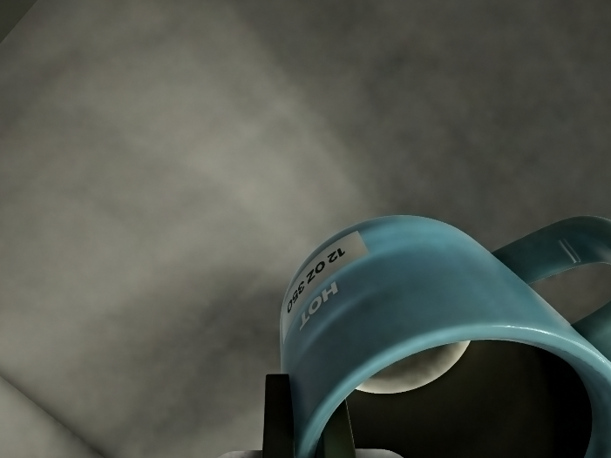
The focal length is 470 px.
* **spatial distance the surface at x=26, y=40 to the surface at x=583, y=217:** 212 millimetres
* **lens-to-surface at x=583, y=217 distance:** 133 millimetres
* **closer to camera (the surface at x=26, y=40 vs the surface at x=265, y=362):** the surface at x=26, y=40
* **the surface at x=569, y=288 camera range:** 236 millimetres
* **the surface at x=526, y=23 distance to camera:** 200 millimetres
